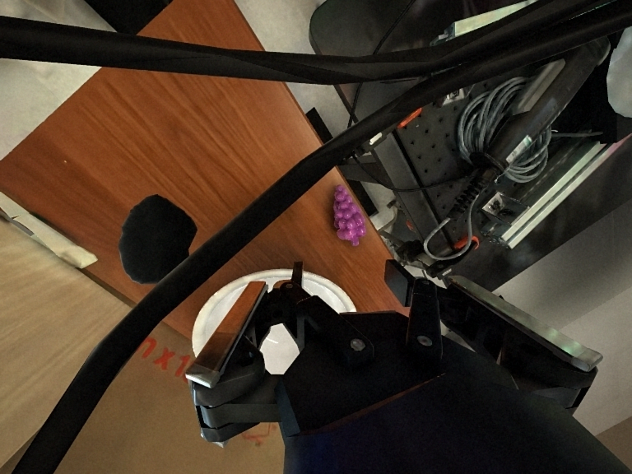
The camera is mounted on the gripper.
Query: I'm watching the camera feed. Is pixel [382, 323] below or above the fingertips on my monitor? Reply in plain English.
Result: Pixel [382, 323] appears below the fingertips in the picture.
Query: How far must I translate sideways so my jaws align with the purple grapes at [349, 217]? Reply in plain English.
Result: Should be 0.021 metres to the right.
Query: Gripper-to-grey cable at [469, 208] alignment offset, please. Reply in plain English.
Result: Shift it 0.246 metres to the right and 0.025 metres up.
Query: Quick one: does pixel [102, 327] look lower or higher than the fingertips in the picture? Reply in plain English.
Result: In the picture, pixel [102, 327] appears lower than the fingertips.
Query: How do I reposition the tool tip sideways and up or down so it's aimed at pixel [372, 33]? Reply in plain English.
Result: Move the gripper 0.055 metres to the right and 0.254 metres up.
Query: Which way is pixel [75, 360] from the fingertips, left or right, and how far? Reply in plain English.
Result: Approximately 0.289 metres to the left.
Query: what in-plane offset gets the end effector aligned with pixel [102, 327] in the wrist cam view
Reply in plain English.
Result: Just 0.292 metres to the left and 0.106 metres down.
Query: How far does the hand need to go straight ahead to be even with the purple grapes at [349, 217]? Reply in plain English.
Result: The purple grapes at [349, 217]: 0.081 metres.
